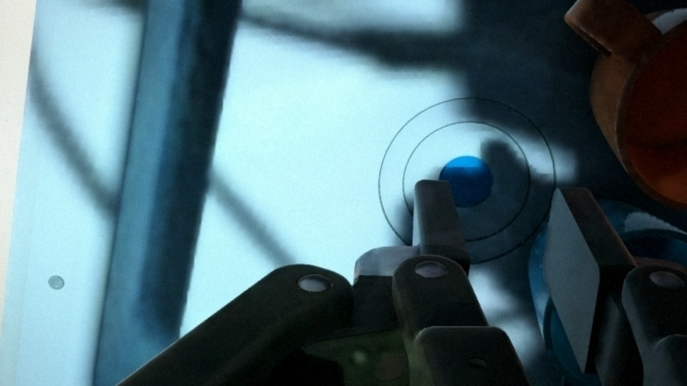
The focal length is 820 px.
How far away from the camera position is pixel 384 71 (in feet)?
0.845

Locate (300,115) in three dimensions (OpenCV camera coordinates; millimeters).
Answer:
(-14, -25, 261)

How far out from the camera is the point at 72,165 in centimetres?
20.0

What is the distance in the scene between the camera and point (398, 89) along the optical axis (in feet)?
0.853

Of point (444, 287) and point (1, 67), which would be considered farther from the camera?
point (1, 67)

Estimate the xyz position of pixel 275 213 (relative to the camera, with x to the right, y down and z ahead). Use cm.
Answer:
(-2.3, 0.7, 27.2)

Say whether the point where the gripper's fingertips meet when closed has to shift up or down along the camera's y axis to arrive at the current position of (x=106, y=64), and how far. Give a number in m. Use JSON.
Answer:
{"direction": "up", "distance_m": 0.037}

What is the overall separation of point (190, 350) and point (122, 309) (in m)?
0.147

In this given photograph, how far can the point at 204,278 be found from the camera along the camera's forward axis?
27.8cm

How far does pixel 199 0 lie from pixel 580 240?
0.145 metres

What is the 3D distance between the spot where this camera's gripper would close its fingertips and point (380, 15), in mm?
101

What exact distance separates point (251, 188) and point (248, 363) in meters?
0.166

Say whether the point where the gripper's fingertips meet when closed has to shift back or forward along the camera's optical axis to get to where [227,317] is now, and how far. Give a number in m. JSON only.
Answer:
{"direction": "back", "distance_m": 0.061}

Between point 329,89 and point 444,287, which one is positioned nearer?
point 444,287

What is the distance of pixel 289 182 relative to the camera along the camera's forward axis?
0.269 metres

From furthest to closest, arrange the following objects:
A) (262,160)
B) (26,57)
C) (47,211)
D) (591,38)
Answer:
(26,57)
(262,160)
(591,38)
(47,211)

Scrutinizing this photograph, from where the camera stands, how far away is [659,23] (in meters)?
0.226

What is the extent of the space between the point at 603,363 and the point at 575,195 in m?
0.039

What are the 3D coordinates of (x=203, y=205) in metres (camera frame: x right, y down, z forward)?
(-0.046, 0.004, 0.269)

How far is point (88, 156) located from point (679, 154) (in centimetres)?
18.1

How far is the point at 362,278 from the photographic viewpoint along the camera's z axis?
0.136 meters

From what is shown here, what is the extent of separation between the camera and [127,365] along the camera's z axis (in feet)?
0.828

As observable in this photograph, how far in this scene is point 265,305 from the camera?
0.382 feet

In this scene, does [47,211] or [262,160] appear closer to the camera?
[47,211]

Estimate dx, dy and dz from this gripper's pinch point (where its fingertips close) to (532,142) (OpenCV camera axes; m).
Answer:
(0.030, -0.024, 0.096)

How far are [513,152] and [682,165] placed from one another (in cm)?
5.2

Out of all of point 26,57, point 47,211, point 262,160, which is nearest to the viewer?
point 47,211
